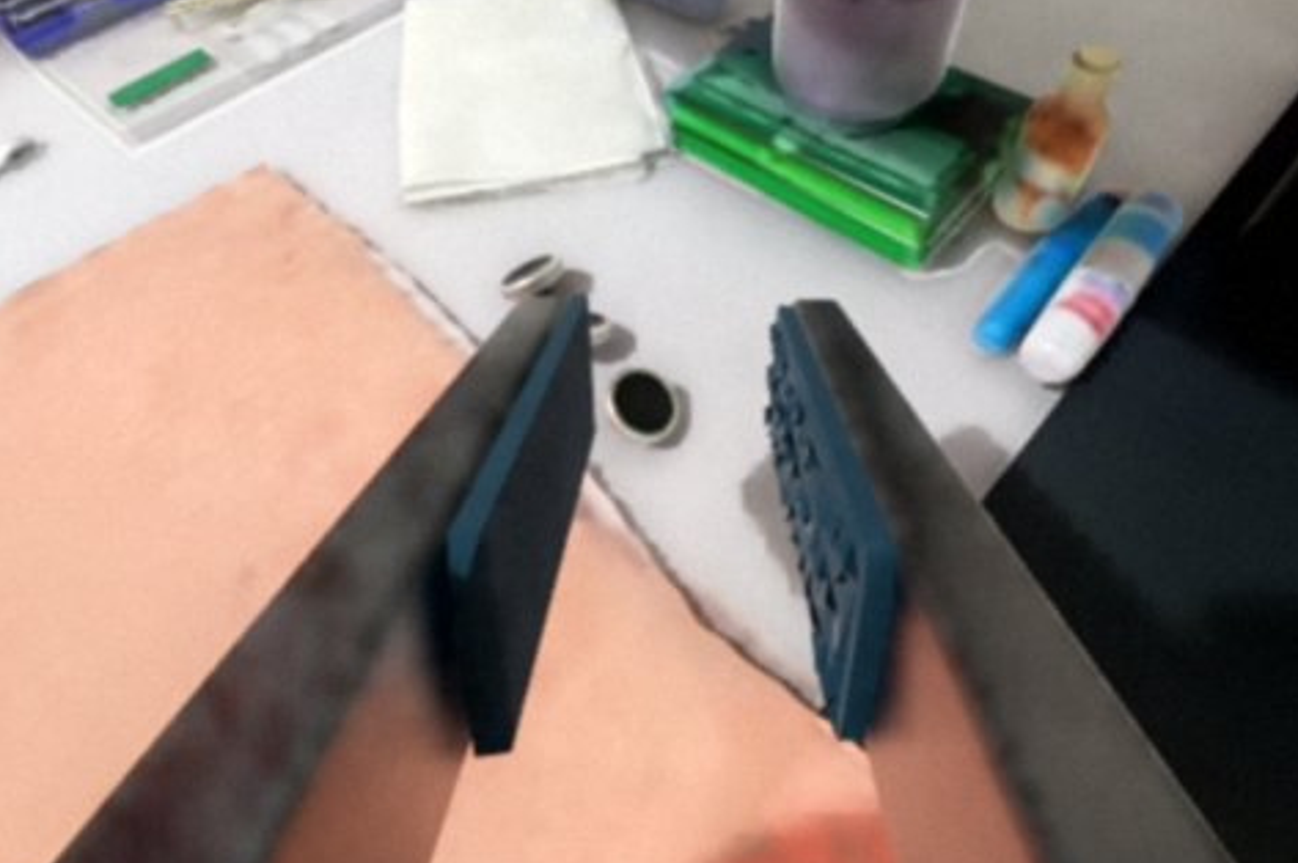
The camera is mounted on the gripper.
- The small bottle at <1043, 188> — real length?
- 30 mm
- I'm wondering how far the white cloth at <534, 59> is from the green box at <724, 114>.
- 79 mm
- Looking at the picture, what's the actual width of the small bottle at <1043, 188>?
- 18 mm
